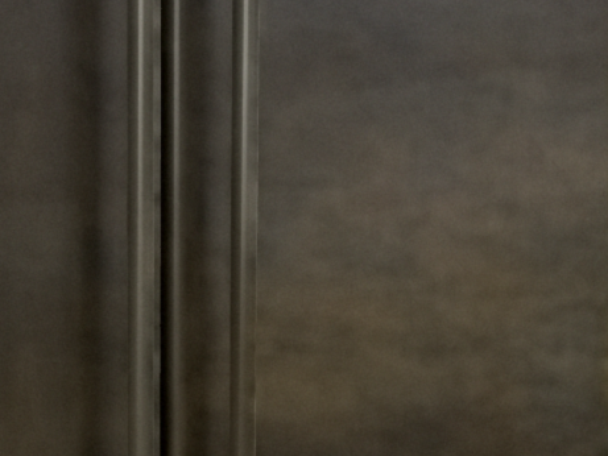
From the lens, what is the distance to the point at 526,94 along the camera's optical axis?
329.9 centimetres

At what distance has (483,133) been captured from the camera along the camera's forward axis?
3.287m

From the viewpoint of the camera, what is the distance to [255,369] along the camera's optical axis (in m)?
3.176

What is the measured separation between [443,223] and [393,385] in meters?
0.148

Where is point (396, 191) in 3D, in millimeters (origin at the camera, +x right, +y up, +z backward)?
(79, 31, -3259)

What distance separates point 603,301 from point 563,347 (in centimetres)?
5.5

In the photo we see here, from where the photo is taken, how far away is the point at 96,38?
307.8 centimetres

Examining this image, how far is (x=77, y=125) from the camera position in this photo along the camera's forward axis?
3.090m

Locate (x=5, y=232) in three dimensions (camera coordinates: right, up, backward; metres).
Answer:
(-0.240, -0.004, -3.084)

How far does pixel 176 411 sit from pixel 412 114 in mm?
322

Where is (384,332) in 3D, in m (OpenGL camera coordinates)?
(0.069, -0.090, -3.293)

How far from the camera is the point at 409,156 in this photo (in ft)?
10.683

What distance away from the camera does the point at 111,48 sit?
3086mm

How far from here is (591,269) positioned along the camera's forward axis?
3.383 m

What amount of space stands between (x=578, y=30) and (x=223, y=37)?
0.349 metres

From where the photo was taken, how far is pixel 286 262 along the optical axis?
322.4 centimetres

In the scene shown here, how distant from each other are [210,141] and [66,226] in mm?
143

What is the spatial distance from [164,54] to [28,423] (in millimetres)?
323
